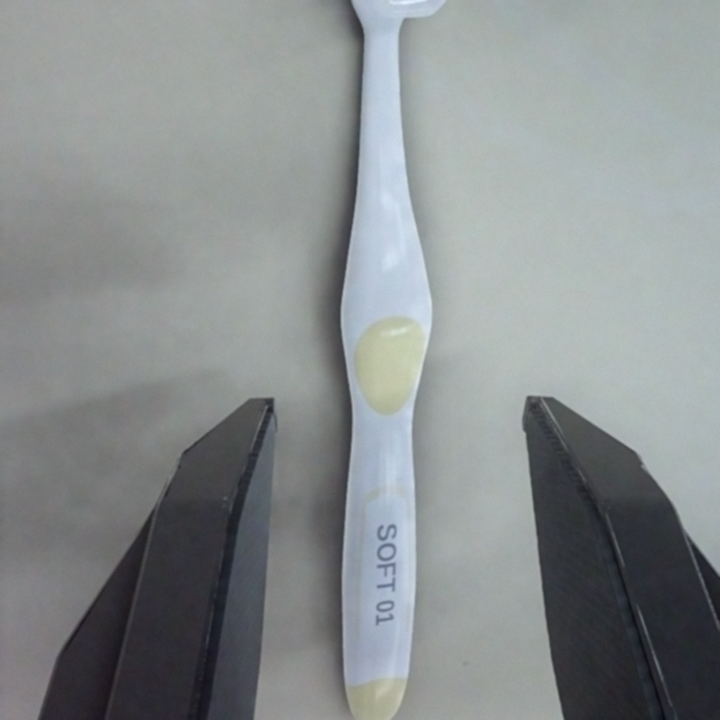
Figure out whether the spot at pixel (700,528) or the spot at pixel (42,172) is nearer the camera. the spot at pixel (42,172)
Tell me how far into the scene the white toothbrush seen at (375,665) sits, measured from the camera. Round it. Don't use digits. sixteen centimetres
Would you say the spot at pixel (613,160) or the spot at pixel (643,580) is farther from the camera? the spot at pixel (613,160)
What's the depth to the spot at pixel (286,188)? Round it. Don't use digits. twelve centimetres
